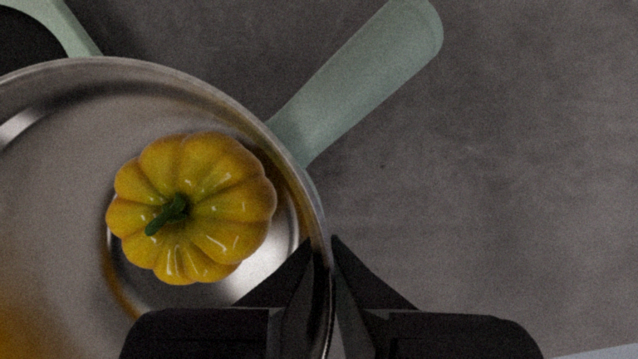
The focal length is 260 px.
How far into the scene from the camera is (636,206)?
0.312 m

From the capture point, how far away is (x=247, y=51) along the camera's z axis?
29.1cm

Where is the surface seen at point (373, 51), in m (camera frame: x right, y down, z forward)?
(0.022, -0.051, 0.103)

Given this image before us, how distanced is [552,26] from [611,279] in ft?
1.013

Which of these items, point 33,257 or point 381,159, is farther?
point 381,159

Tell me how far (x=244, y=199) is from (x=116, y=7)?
31.6 centimetres

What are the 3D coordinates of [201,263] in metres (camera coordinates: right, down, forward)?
(-0.055, 0.039, 0.121)

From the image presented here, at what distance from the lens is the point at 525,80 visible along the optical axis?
0.307 m

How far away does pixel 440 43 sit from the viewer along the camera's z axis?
11.1 cm

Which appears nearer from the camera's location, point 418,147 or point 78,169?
point 78,169

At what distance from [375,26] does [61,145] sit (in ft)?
0.495

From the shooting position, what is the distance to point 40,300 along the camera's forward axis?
0.131m

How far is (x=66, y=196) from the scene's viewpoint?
0.142 metres

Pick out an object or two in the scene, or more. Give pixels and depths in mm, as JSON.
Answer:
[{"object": "yellow pumpkin", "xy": [181, 203], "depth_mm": 118}]

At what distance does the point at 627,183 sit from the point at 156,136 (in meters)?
0.494

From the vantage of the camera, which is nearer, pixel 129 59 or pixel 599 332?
pixel 129 59

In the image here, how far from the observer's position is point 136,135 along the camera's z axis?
0.494ft

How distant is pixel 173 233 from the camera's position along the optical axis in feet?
0.397
